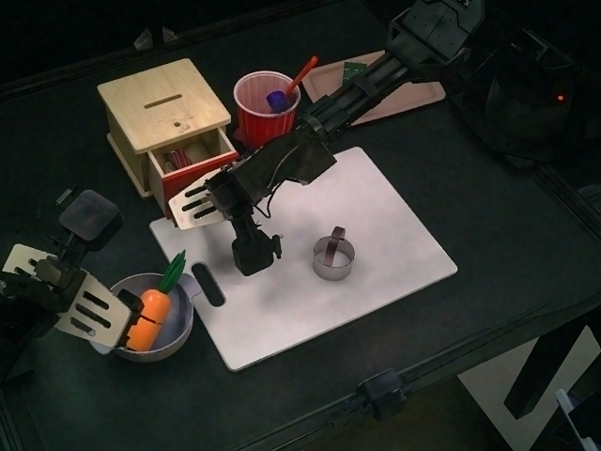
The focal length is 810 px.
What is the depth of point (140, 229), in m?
1.163
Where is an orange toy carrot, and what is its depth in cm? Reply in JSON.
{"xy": [155, 301], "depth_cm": 100.8}
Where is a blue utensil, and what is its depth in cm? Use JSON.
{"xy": [275, 101], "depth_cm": 112.3}
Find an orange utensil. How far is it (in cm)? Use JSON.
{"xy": [311, 62], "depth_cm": 113.8}
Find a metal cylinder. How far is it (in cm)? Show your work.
Position in the image: (339, 237)
Edge pixels: (313, 249), (353, 257)
Span in the image = sqrt((353 - 313)^2 + (257 - 249)^2) = 41 px
Real span: about 5.8 cm
Depth = focal length * real span / span in the image = 810 * 5.8 / 41 = 114.6 cm
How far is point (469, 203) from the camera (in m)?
1.231
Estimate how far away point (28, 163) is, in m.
1.232
